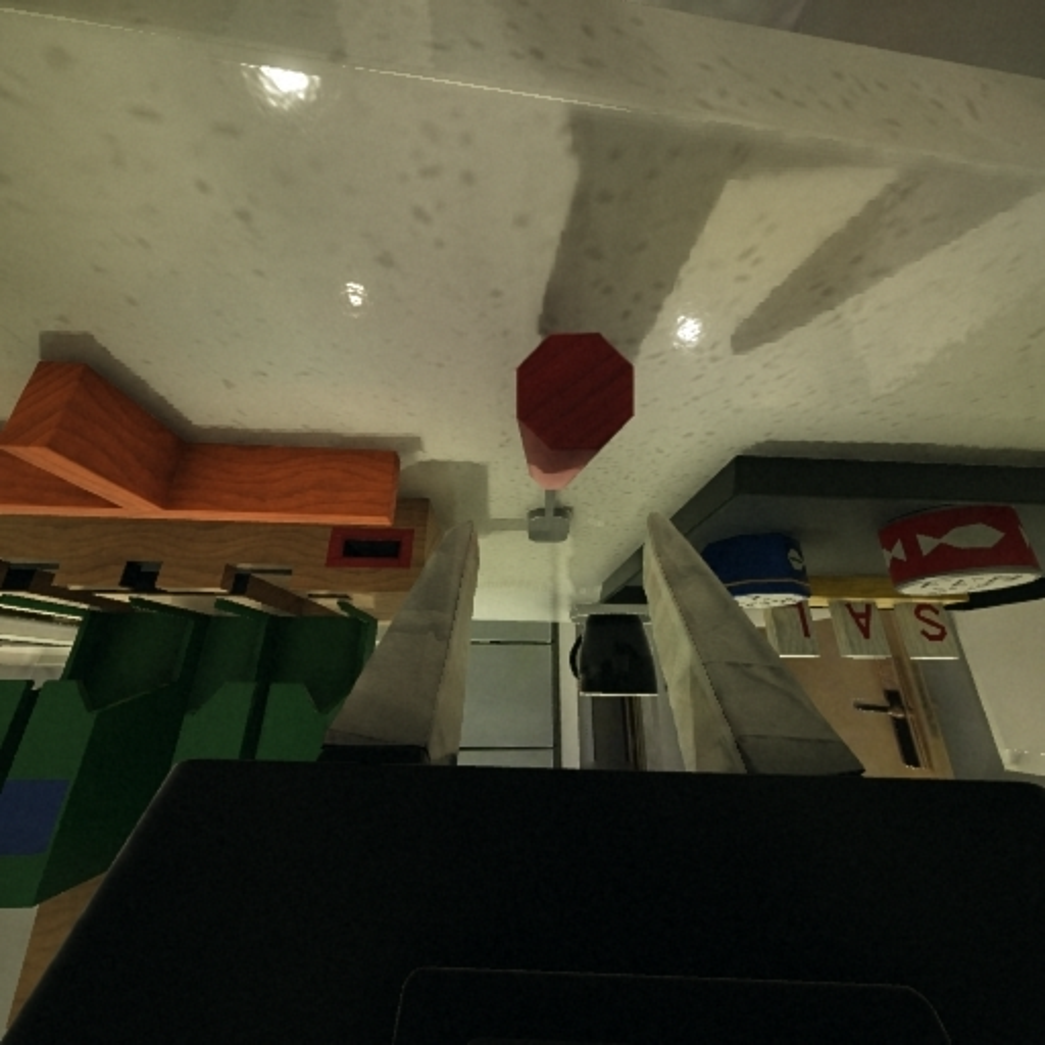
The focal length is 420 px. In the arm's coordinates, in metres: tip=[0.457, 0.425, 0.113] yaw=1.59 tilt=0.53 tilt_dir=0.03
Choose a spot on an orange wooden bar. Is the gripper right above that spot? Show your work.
Orange wooden bar: at (72, 470)
Where the gripper would land: (558, 481)
Error right in the picture ≈ -0.149 m
Error up in the picture ≈ 0.004 m
Picture right, in the arm's axes = (cos(yaw), sin(yaw)) = (cos(1.59), sin(1.59)) = (-0.019, 1.000)
Picture up, in the arm's axes = (-sin(yaw), cos(yaw)) = (-1.000, -0.019)
Move = error right × picture right + error up × picture up = -0.149 × (-0.019, 1.000) + 0.004 × (-1.000, -0.019) = (-0.001, -0.149) m
Target = tip + move = (0.457, 0.425) + (-0.001, -0.149) = (0.456, 0.276) m
Length of the move = √((-0.001)² + (-0.149)²) = 0.149 m
Lined up (within 0.02 m)? 0.149 ≥ 0.02, so no
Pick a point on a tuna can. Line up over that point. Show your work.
Tuna can: at (986, 539)
Where the gripper would land: (558, 481)
Error right in the picture ≈ 0.202 m
Error up in the picture ≈ -0.084 m
Picture right, in the arm's axes = (cos(yaw), sin(yaw)) = (cos(1.59), sin(1.59)) = (-0.019, 1.000)
Picture up, in the arm's axes = (-sin(yaw), cos(yaw)) = (-1.000, -0.019)
Move = error right × picture right + error up × picture up = 0.202 × (-0.019, 1.000) + (-0.084) × (-1.000, -0.019) = (0.080, 0.204) m
Target = tip + move = (0.457, 0.425) + (0.080, 0.204) = (0.537, 0.629) m
Length of the move = √(0.080² + 0.204²) = 0.219 m
Lined up before moving (within 0.02 m)? 0.219 ≥ 0.02, so no
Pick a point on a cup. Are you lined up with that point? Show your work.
Cup: at (605, 637)
Where the gripper would land: (558, 481)
Error right in the picture ≈ 0.066 m
Error up in the picture ≈ -0.383 m
Picture right, in the arm's axes = (cos(yaw), sin(yaw)) = (cos(1.59), sin(1.59)) = (-0.019, 1.000)
Picture up, in the arm's axes = (-sin(yaw), cos(yaw)) = (-1.000, -0.019)
Move = error right × picture right + error up × picture up = 0.066 × (-0.019, 1.000) + (-0.383) × (-1.000, -0.019) = (0.382, 0.073) m
Target = tip + move = (0.457, 0.425) + (0.382, 0.073) = (0.839, 0.498) m
Length of the move = √(0.382² + 0.073²) = 0.389 m
Lined up (within 0.02 m)? 0.389 ≥ 0.02, so no
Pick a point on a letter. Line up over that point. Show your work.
Letter: at (856, 639)
Where the gripper would land: (558, 481)
Error right in the picture ≈ 0.247 m
Error up in the picture ≈ -0.251 m
Picture right, in the arm's axes = (cos(yaw), sin(yaw)) = (cos(1.59), sin(1.59)) = (-0.019, 1.000)
Picture up, in the arm's axes = (-sin(yaw), cos(yaw)) = (-1.000, -0.019)
Move = error right × picture right + error up × picture up = 0.247 × (-0.019, 1.000) + (-0.251) × (-1.000, -0.019) = (0.246, 0.252) m
Target = tip + move = (0.457, 0.425) + (0.246, 0.252) = (0.703, 0.677) m
Length of the move = √(0.246² + 0.252²) = 0.352 m
Lined up before moving (within 0.02 m)? 0.352 ≥ 0.02, so no
